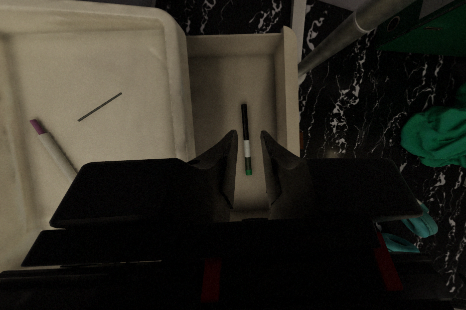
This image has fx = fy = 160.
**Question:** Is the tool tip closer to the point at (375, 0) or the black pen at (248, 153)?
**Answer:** black pen at (248, 153)

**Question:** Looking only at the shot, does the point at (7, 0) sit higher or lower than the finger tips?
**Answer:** higher

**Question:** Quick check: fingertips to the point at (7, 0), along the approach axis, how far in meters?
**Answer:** 0.085

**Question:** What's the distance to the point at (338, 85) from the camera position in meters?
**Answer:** 0.426

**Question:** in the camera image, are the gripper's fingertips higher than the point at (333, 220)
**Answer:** yes

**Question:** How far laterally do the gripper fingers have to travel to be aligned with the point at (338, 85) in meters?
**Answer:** 0.229 to the right

